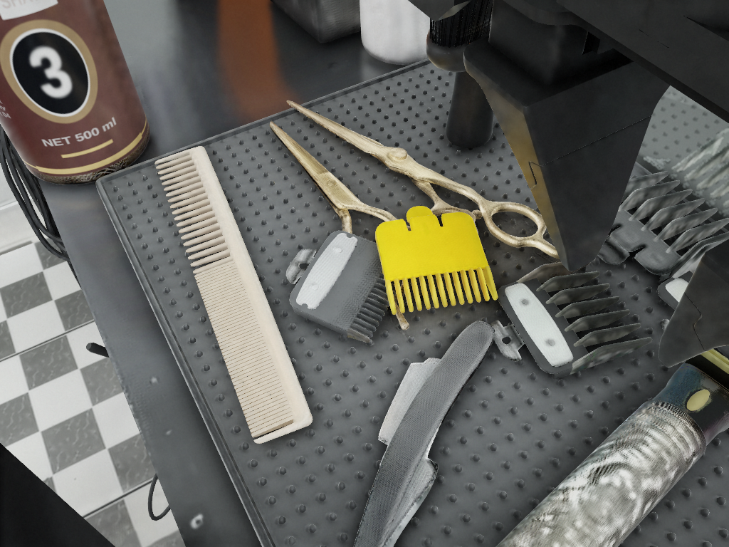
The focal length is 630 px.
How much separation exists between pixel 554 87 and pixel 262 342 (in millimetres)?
164

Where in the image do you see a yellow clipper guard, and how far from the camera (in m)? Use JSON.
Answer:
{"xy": [401, 253], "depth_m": 0.281}

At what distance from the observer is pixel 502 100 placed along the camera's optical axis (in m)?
0.15

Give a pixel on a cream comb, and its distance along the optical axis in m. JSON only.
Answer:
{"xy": [244, 297], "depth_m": 0.283}

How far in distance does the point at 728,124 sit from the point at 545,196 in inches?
6.53

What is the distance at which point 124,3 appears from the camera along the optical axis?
0.48 meters

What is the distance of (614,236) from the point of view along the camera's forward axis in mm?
294

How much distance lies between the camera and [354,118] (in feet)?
1.21

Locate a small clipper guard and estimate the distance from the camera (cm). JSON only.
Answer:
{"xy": [342, 300], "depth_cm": 27.5}

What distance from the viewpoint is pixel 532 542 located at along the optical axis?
19.2 centimetres

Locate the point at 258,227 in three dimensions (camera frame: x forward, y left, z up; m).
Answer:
(0.318, 0.053, 0.023)

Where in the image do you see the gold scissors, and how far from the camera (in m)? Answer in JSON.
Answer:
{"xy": [389, 159], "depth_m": 0.334}

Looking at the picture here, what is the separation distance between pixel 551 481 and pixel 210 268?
17.3cm

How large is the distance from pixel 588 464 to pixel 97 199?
0.28 metres

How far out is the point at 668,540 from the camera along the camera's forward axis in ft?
0.71

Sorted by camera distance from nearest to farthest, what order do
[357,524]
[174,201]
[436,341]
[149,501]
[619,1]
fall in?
[619,1], [357,524], [436,341], [174,201], [149,501]

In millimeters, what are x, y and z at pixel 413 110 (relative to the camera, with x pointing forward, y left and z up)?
(375, -29, 96)

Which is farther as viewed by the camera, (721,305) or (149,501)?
(149,501)

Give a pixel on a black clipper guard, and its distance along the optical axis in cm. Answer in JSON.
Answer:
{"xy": [552, 355], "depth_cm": 25.4}

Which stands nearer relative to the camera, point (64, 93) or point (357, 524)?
point (357, 524)

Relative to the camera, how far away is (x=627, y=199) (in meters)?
0.30

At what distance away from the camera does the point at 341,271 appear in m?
0.28
